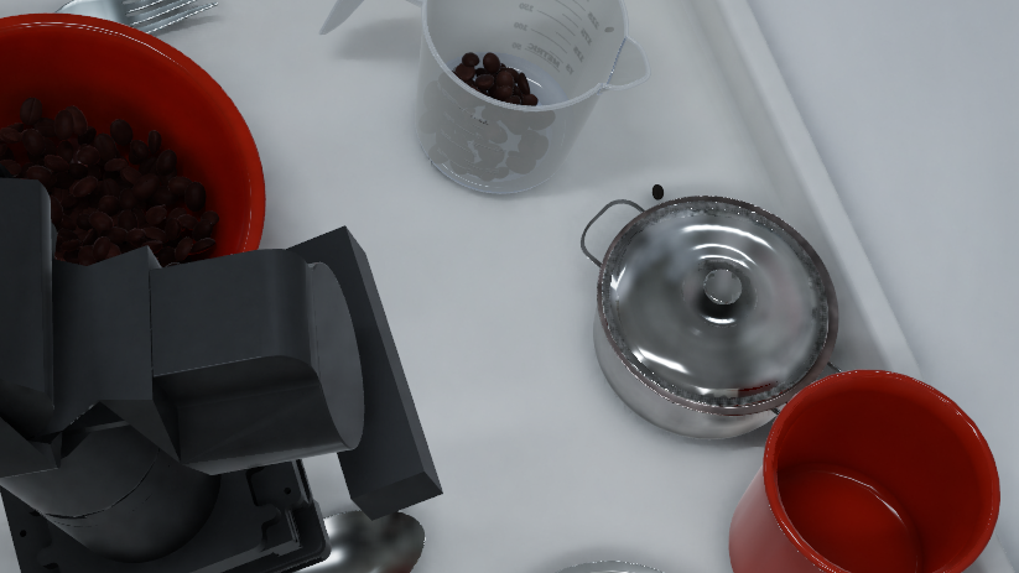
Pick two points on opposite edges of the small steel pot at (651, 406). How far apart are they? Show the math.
True size ≈ 9.9 cm
Edge pixels: (593, 329), (836, 297)
Apparent size = √((836 - 593)² + (329 - 297)²) = 245 px
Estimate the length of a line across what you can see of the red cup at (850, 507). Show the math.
True size ≈ 8.9 cm
Edge pixels: (756, 475), (981, 552)
Apparent size = √((981 - 756)² + (552 - 475)²) = 238 px
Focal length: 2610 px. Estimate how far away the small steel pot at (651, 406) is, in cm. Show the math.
Distance = focal length · true size / apparent size = 2610 · 9.9 / 245 = 105.5 cm
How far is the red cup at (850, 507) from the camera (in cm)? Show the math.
Distance = focal length · true size / apparent size = 2610 · 8.9 / 238 = 97.6 cm
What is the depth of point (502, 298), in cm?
107.7
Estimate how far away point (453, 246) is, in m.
1.084
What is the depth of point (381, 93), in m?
1.110
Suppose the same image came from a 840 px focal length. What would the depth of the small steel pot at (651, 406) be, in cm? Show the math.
Distance = focal length · true size / apparent size = 840 · 9.9 / 245 = 33.9 cm
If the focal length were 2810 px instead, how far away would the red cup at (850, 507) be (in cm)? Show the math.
Distance = focal length · true size / apparent size = 2810 · 8.9 / 238 = 105.1 cm
